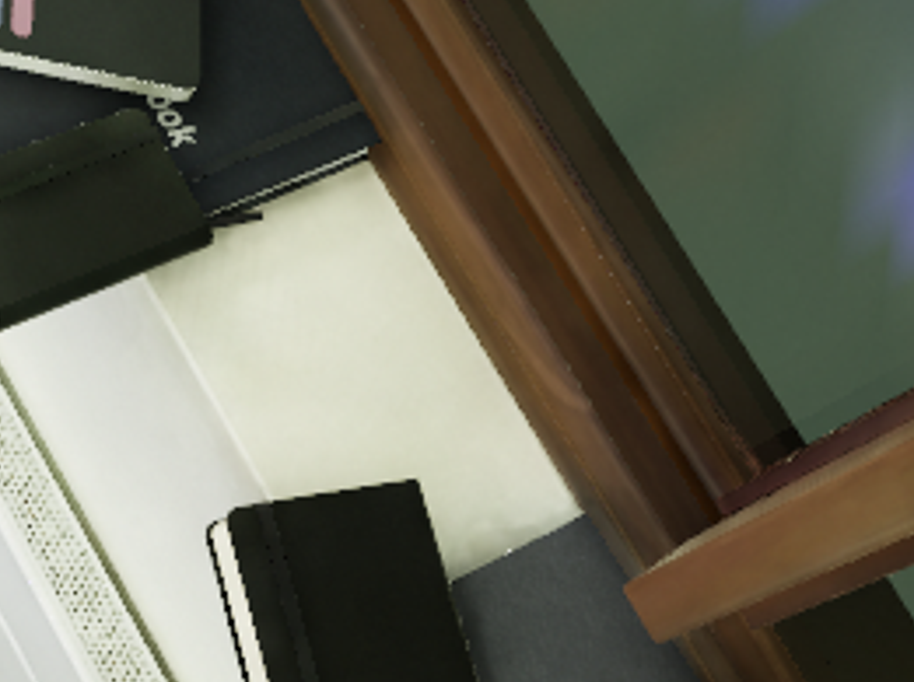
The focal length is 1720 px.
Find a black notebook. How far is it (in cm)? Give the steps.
Pixel: (127, 208)
Edge pixels: (62, 133), (122, 282)
Size in pixels = √((122 - 62)² + (282 - 133)²) = 161 px
True size ≈ 7.0 cm
Distance from the camera = focal length · true size / size in pixels = 1720 · 7.0 / 161 = 74.8 cm
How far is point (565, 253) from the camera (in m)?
0.821
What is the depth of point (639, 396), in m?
0.820
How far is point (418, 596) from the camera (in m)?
0.714
